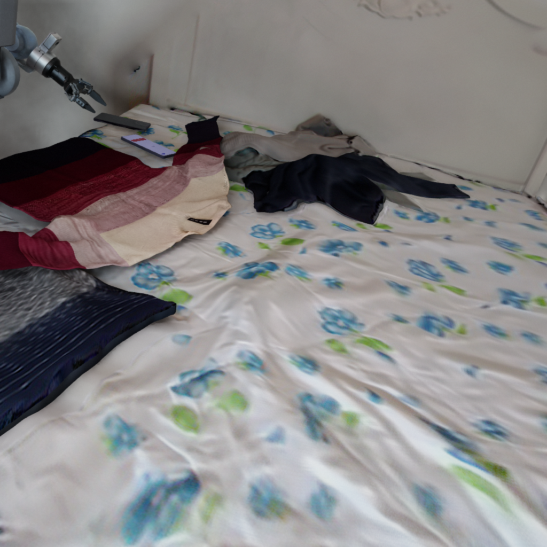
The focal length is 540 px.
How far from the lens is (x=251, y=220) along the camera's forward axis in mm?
1352

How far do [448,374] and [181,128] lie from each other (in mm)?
1290

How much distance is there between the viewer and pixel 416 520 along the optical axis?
631 mm

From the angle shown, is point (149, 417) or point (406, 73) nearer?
point (149, 417)

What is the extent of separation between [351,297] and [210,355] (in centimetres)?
37.1

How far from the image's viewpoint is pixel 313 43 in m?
1.852

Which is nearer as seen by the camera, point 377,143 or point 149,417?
point 149,417

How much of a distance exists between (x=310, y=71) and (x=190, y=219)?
36.02 inches

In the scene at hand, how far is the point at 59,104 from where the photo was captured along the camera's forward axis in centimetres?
201.8

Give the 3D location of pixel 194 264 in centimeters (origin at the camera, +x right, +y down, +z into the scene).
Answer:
(-15.9, -1.8, 110.0)

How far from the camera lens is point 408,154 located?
1.987 meters

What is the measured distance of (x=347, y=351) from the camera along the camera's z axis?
0.934 metres

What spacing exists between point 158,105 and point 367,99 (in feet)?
2.475

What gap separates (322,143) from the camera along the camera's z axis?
1.849 m

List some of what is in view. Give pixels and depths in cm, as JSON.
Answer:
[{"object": "black phone", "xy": [126, 124], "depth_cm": 170.6}, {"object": "beige grey sweater", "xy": [328, 132], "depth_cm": 196.8}, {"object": "dark navy sweater", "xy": [362, 181], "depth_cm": 158.3}]

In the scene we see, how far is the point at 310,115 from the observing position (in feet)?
6.419

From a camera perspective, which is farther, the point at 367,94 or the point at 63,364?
the point at 367,94

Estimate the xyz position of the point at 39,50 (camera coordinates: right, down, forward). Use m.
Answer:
(-0.699, -0.665, 1.622)
